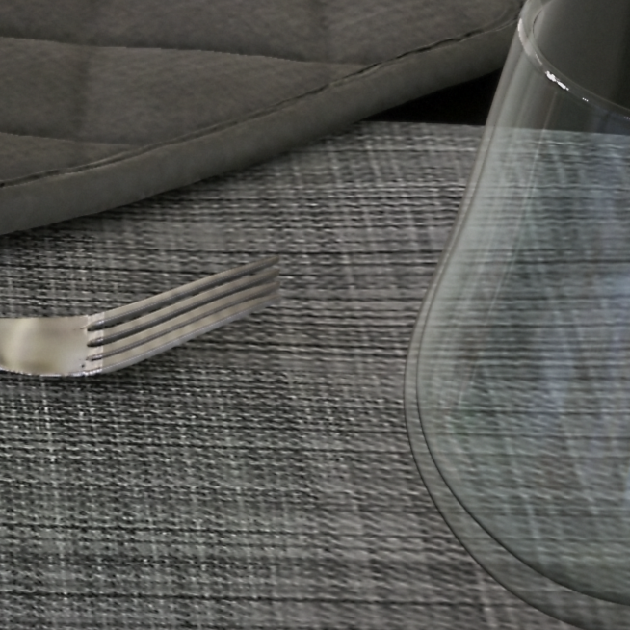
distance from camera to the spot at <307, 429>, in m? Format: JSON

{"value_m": 0.750}

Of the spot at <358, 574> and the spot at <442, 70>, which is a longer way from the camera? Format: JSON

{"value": "spot at <442, 70>"}

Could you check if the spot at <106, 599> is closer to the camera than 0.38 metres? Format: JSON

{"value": false}

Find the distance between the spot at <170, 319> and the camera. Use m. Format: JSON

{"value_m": 0.761}

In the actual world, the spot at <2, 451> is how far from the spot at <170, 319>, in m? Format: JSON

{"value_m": 0.049}

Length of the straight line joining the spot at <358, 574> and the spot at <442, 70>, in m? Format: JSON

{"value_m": 0.193}

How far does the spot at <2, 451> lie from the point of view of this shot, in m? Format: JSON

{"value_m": 0.731}

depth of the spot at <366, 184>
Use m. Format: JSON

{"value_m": 0.833}

